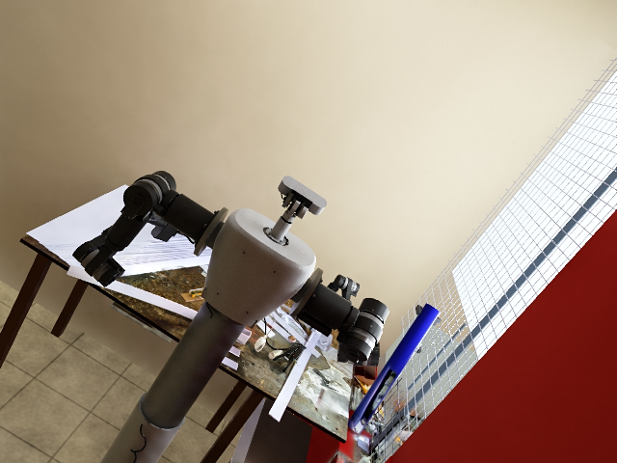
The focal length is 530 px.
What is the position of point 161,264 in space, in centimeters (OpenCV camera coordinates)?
(-65.4, 14.8, 237.3)

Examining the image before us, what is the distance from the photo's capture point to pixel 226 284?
5.250 ft

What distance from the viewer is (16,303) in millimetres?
2240

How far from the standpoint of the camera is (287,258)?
5.109 ft

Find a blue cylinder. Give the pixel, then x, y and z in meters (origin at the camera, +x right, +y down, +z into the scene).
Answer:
[355,422], at (0.197, 0.804, 2.243)

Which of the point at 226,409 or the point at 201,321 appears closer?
the point at 201,321

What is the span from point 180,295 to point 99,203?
2.016 feet

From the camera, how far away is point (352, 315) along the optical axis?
165.5 centimetres

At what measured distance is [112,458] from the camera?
1923mm

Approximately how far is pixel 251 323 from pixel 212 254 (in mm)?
247

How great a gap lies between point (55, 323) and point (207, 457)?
1.277 meters

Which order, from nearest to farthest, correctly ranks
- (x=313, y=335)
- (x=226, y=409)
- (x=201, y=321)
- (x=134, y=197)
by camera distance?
(x=134, y=197) < (x=201, y=321) < (x=313, y=335) < (x=226, y=409)

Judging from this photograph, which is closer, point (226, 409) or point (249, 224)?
point (249, 224)

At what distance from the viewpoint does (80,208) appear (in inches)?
91.94

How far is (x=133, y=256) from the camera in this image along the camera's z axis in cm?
228.8

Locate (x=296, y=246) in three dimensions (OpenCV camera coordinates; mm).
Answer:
(-38, 47, 1666)

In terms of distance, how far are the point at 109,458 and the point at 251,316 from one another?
842 mm

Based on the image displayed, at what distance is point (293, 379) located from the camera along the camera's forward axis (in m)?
2.218

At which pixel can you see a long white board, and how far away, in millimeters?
[294,377], 2233 millimeters
